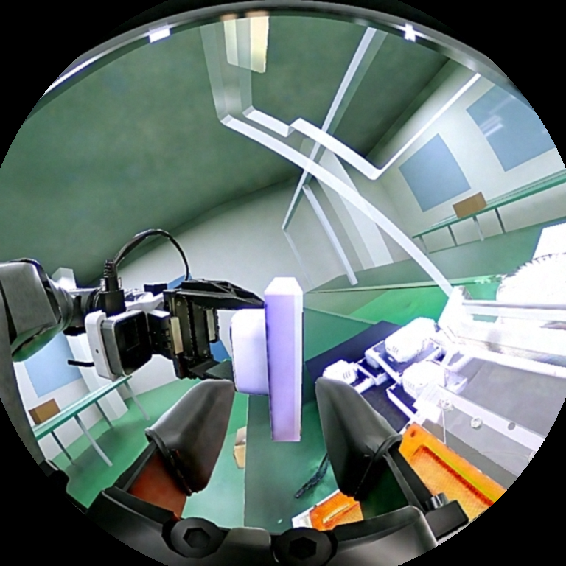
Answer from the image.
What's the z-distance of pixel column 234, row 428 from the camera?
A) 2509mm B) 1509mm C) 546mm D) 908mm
B)
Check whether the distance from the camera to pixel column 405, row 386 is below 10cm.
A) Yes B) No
B)
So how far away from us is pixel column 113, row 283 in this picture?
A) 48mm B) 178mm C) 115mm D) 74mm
C)
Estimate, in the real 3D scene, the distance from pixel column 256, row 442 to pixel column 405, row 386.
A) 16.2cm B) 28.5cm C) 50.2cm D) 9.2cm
B)
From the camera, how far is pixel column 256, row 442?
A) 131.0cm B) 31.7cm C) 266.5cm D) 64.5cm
B)
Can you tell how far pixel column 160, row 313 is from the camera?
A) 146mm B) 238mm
A)
